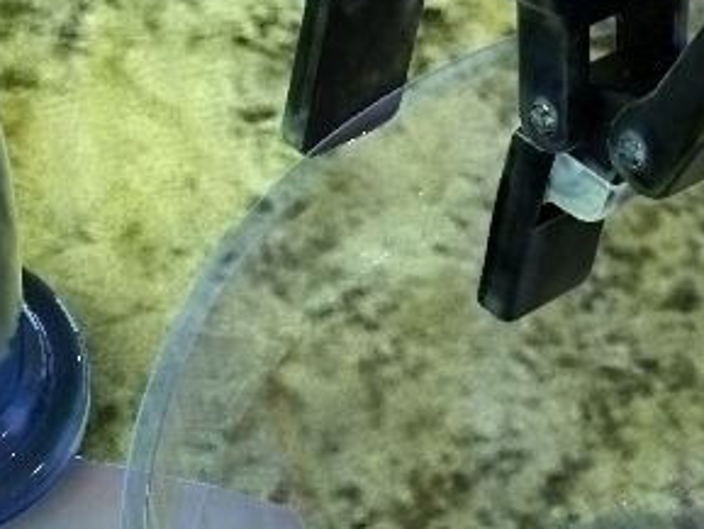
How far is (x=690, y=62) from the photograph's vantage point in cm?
69.7

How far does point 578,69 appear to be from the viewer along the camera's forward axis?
2.360 feet

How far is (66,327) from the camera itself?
0.899 meters

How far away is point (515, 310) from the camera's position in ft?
2.482

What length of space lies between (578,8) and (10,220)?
0.163m

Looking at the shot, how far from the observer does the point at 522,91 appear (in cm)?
72.8

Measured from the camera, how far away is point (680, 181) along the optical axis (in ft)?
2.332

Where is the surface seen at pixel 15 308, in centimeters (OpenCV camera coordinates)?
(-6.1, 0.8, 86.3)

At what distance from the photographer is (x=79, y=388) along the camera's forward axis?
892 millimetres

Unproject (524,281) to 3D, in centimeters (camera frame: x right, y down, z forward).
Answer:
(2.7, 0.3, 75.4)

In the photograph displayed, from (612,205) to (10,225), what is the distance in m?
0.150

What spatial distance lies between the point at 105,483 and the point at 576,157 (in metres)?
0.185

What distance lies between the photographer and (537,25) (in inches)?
28.34

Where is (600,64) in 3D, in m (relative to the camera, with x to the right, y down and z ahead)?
(0.038, -0.031, 0.731)

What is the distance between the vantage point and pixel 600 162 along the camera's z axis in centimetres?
73.0
